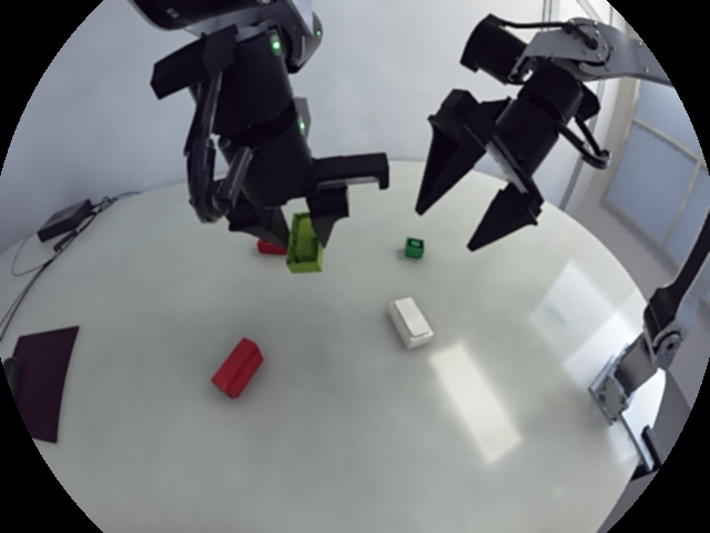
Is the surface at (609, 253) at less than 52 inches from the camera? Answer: Yes.
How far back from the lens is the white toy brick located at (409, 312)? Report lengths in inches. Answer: 12.2 inches.
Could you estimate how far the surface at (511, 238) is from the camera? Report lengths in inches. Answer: 21.1 inches.
